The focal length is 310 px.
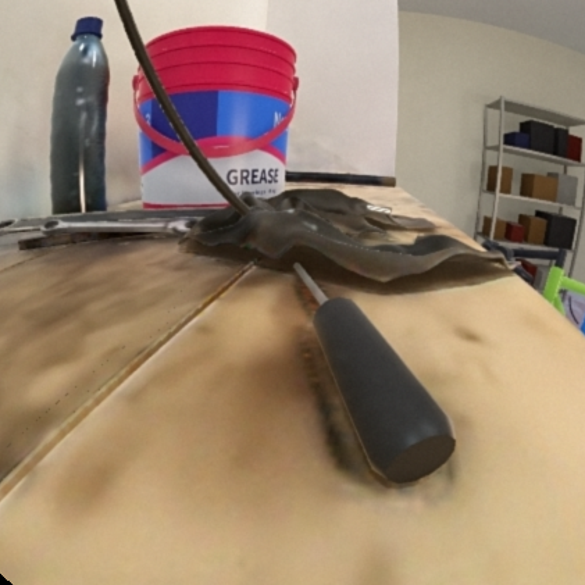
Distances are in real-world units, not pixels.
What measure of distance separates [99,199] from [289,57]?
25.3 cm

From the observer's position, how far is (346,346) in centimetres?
6.2

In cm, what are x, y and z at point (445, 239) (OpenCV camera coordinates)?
(9.2, -3.0, 16.8)

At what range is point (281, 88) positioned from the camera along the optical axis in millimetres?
278

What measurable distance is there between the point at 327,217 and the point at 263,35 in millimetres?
206

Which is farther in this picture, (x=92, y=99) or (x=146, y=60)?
(x=92, y=99)

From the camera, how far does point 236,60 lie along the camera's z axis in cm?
23.0

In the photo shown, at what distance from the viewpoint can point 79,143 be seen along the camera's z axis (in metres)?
0.206

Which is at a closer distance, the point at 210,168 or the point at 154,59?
the point at 210,168

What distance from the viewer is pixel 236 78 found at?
0.787ft

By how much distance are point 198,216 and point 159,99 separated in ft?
0.473

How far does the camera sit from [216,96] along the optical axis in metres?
0.242

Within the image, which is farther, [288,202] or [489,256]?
[288,202]

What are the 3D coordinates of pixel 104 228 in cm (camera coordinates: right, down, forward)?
(-13.1, -4.0, 18.4)

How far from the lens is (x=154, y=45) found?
0.726 ft

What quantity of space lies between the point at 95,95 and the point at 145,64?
19.2cm

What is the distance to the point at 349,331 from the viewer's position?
6.5cm

